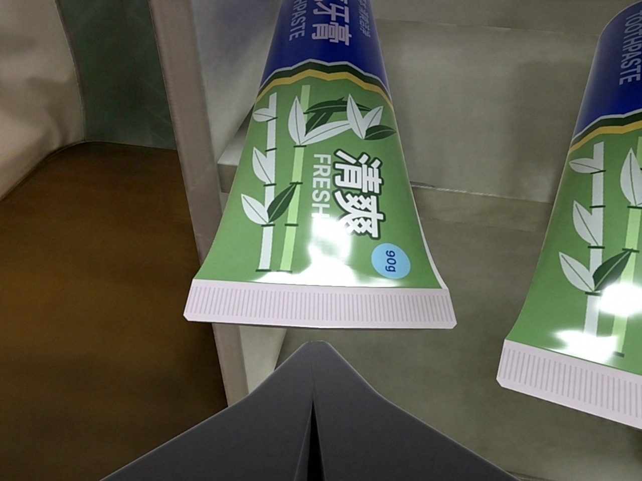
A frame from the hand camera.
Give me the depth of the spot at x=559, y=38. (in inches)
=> 9.6 in
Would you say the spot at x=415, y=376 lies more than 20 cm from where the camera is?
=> yes
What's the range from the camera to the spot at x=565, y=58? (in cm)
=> 22.8 cm
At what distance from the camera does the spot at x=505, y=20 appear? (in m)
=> 0.359 m
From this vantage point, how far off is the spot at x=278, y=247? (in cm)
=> 11.8 cm
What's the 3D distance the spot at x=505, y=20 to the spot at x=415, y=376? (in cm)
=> 24.3 cm
